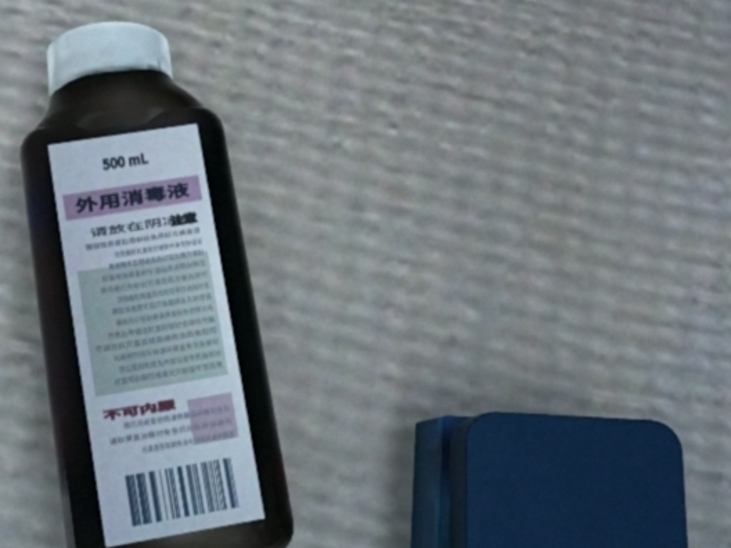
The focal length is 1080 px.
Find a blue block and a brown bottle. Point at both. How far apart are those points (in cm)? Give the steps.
Blue block: pixel (503, 507), depth ≈ 29.3 cm
Brown bottle: pixel (187, 388), depth ≈ 29.5 cm
Offset in the image plane ≈ 9.2 cm
Depth offset = 29.5 - 29.3 = 0.2 cm
Distance = √(offset in the image plane² + depth offset²) = √(9.2² + 0.2²) = 9.2 cm
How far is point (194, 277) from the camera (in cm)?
30.3
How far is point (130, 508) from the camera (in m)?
0.285
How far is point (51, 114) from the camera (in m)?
0.322
